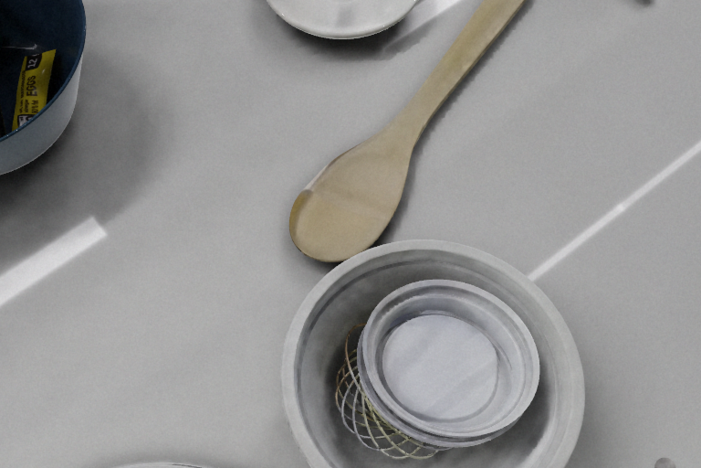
Q1. How wide should I open the fingers to get around the small round container near (x=426, y=390)? Measure in cm.
A1. approximately 9.1 centimeters

Q2. Depth estimate for the small round container near (x=426, y=390), please. Measure in cm.
A2. approximately 33.5 centimeters

Q3. What's the range from the camera to the wooden spoon? Measure in cm.
A3. approximately 41.2 centimeters

